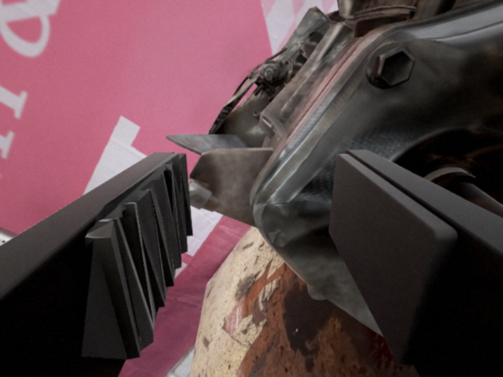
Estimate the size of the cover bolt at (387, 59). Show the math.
Physical span ≈ 1.4 cm
Edge pixels: (381, 46), (398, 84)
Apparent span = sqrt((398 - 381)^2 + (84 - 46)^2) = 42 px
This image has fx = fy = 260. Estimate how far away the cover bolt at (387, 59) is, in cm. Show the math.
Depth = focal length * physical span / apparent span = 260 * 1.4 / 42 = 8.7 cm
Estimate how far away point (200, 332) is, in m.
0.555
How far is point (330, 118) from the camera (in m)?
0.107
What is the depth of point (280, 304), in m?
0.356
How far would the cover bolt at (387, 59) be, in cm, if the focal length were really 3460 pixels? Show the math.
Depth = focal length * physical span / apparent span = 3460 * 1.4 / 42 = 115.3 cm
